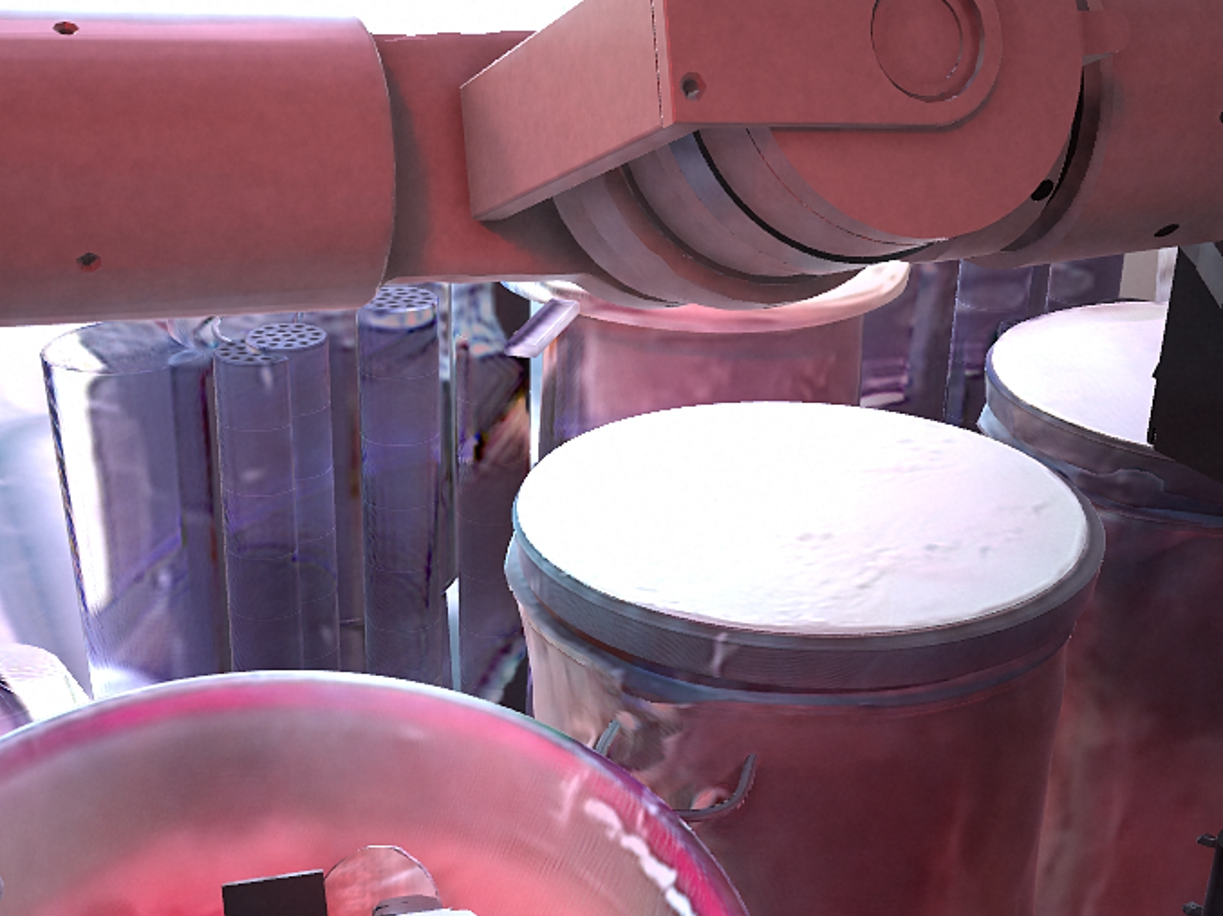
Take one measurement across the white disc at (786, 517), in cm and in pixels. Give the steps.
Physical span ≈ 38.2 cm
Endpoints: (518, 509), (1087, 528)
Span in pixels = sqrt((1087 - 518)^2 + (528 - 509)^2) = 569 px
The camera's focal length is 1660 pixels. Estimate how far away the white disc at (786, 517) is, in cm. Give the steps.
Depth = focal length * physical span / span in pixels = 1660 * 38.2 / 569 = 111.4 cm
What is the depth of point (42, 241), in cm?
46.3
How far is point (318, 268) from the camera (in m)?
0.502
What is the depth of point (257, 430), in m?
1.826
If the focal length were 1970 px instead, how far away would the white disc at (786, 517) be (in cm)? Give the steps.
Depth = focal length * physical span / span in pixels = 1970 * 38.2 / 569 = 132.3 cm
